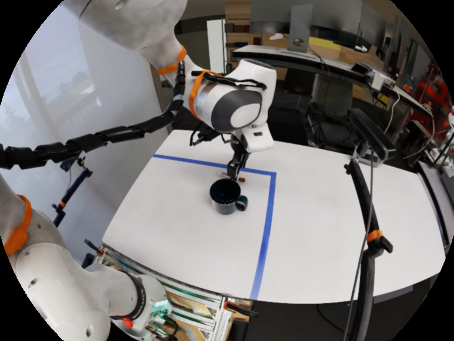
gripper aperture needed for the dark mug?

9.7 cm

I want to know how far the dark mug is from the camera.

61.3 cm

